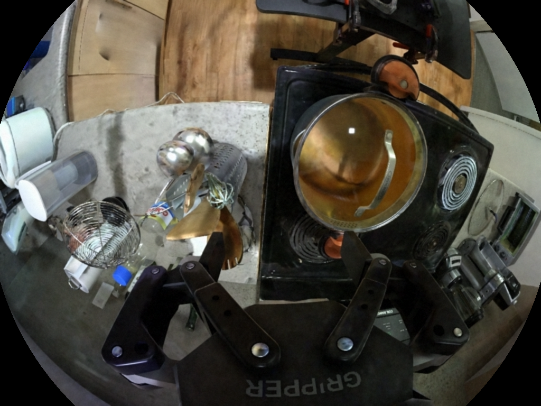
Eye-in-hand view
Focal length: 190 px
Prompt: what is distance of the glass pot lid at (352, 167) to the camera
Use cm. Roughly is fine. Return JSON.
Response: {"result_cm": 24}

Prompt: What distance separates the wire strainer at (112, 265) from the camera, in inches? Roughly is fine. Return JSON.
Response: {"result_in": 10}

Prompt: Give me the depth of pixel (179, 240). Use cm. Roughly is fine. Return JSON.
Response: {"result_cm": 53}

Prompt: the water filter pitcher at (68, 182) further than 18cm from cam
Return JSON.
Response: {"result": true}

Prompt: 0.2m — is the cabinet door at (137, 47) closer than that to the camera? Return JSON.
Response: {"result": false}

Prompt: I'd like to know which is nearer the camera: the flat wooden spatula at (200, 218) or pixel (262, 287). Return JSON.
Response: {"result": "flat wooden spatula at (200, 218)"}

